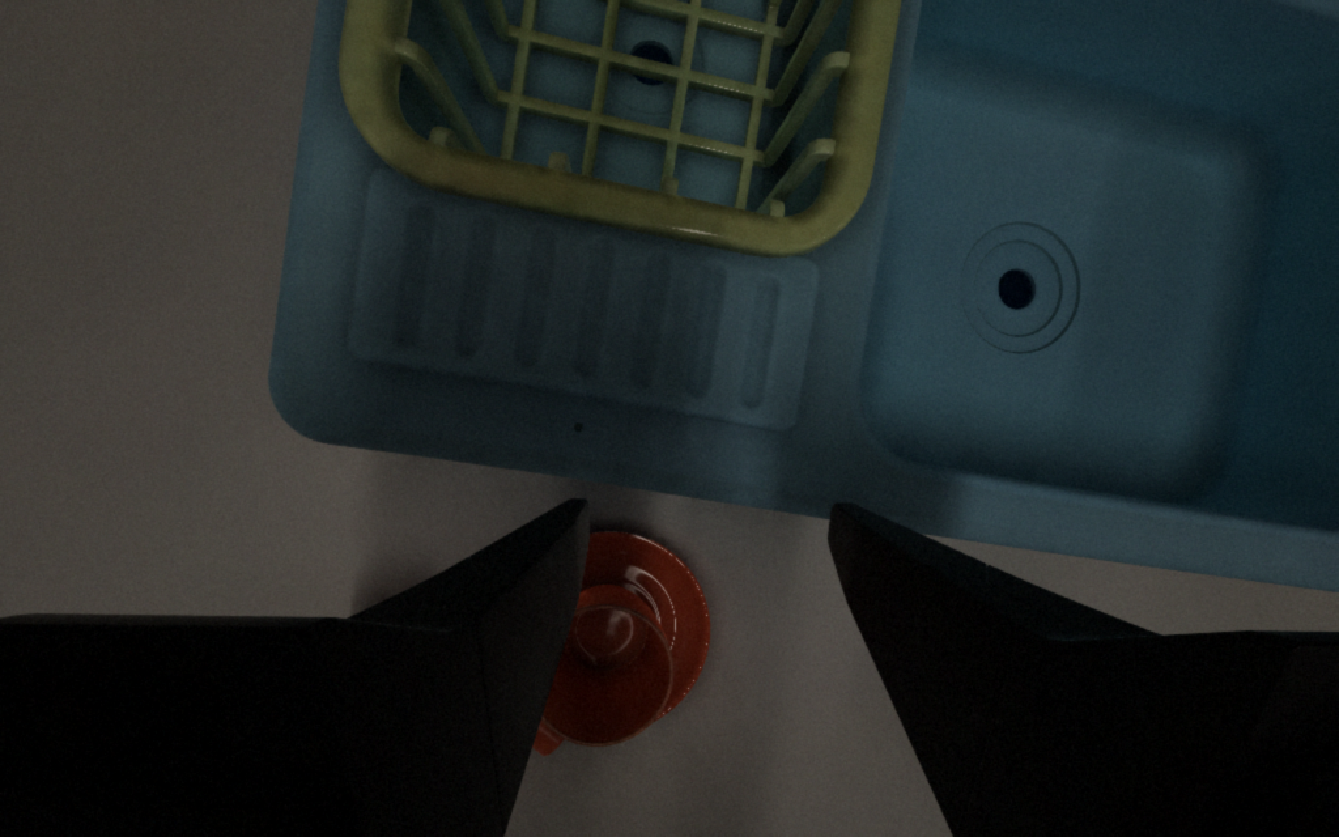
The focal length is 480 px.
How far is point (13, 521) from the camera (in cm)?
21.1
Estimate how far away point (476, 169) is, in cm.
12.1
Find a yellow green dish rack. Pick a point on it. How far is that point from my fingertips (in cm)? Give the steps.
Where the fingertips would meet: pixel (709, 524), depth ≈ 10.9 cm
Yellow green dish rack: pixel (849, 168), depth ≈ 13.2 cm
Forward = object depth − fingertip depth = 13.2 − 10.9 = 2.3 cm
Right of the fingertips ≈ 4.1 cm
Down from the fingertips ≈ -9.3 cm
Straight-line distance = √(forward² + right² + down²) = √(2.3² + 4.1² + (-9.3)²) = 10.4 cm
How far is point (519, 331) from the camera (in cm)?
12.9
